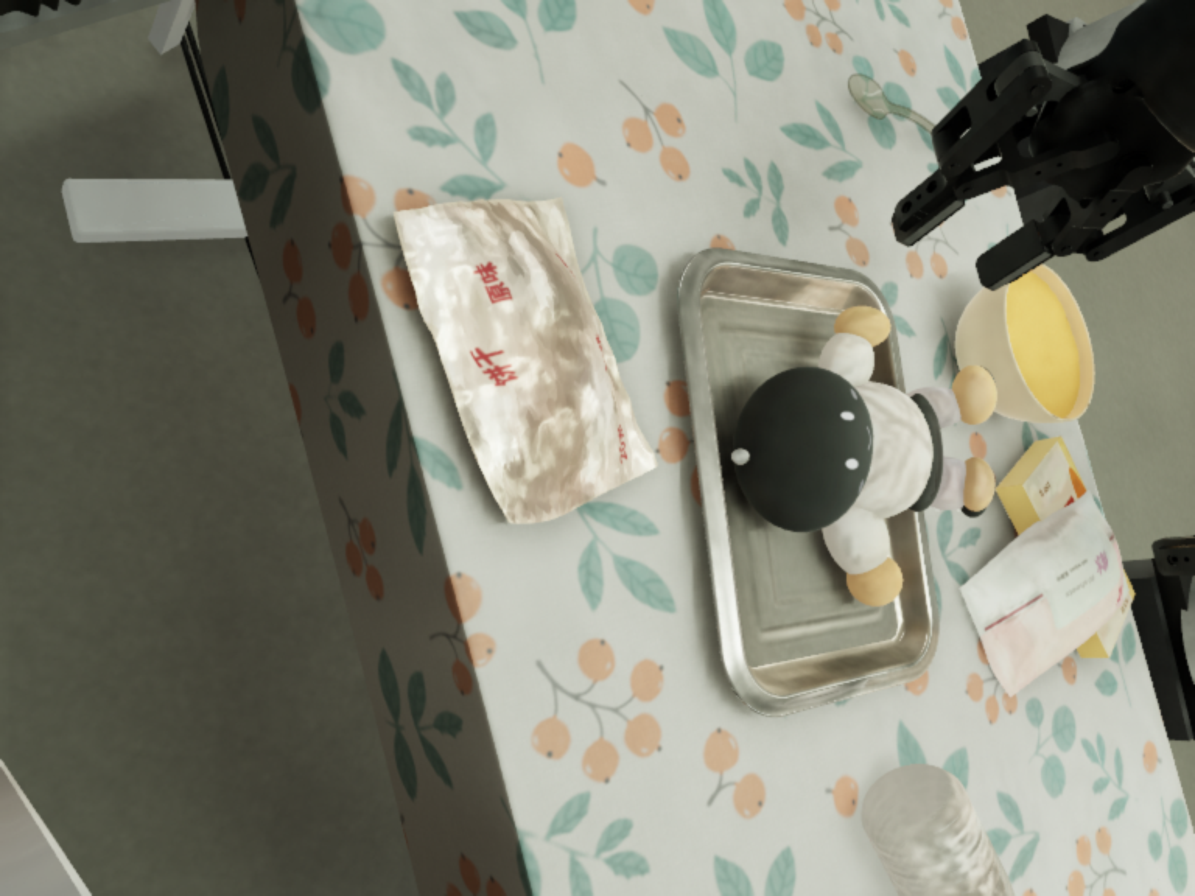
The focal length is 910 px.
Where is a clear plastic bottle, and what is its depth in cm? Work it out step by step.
Pixel: (928, 820)
Edge pixels: (883, 867), (980, 819)
Size in the image = sqrt((980 - 883)**2 + (867 - 819)**2) = 108 px
Actual size ~ 5.8 cm
Distance from the camera = focal length * actual size / size in the image = 910 * 5.8 / 108 = 48.9 cm
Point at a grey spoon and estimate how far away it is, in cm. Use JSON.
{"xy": [869, 97], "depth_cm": 65.5}
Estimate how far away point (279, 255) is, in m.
0.473
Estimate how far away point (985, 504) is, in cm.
51.9
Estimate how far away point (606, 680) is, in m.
0.432
